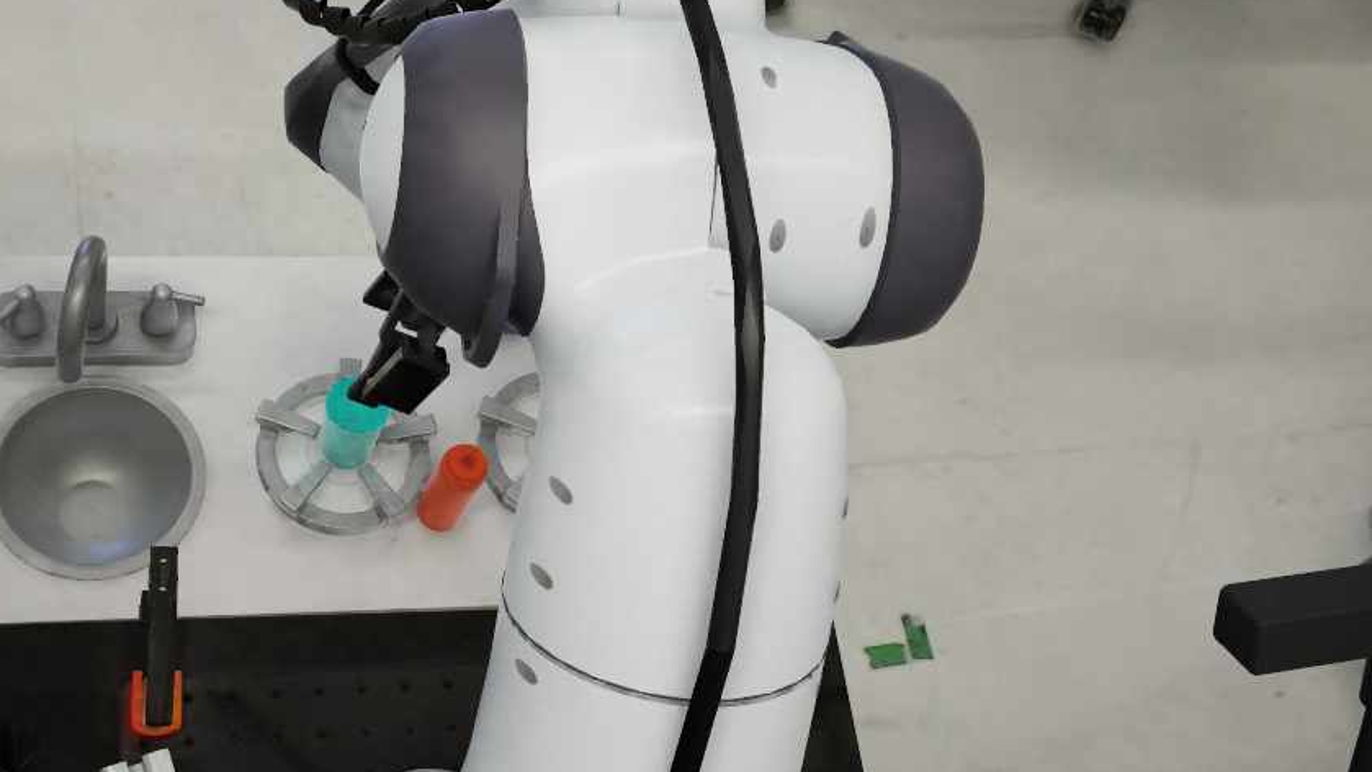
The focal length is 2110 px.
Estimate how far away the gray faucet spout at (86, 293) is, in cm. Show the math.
Real size ≈ 10.5 cm
Opposite edges: (72, 382), (96, 235)
Size in the image = √((96 - 72)² + (382 - 235)²) = 149 px
Distance = focal length · real size / size in the image = 2110 · 10.5 / 149 = 148.7 cm
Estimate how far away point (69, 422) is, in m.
1.613
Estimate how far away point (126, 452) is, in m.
1.626
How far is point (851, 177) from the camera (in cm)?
70.3
